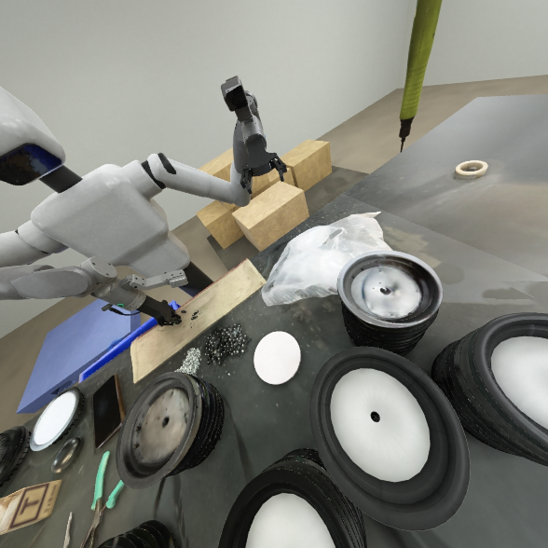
What's the range from the camera to the surface at x=417, y=297? In mm, please. Number only.
258
What's the depth of the green handled pliers at x=97, y=502 in this frame? In mm, please. Number only.
381
What's the depth to the surface at x=18, y=467? In mm, please. Number only.
506
For this photo, is the surface at x=305, y=360 or the surface at x=426, y=405 closer to the camera?
surface at x=426, y=405
Find which of the surface at x=214, y=517 and the surface at x=188, y=447 lies farther from the camera.
surface at x=214, y=517
Any idea how far the green handled pliers at x=97, y=502 is from the surface at x=214, y=517? In mm, please. Number only.
275
distance camera the surface at x=153, y=528
In mm, please. Number only.
298
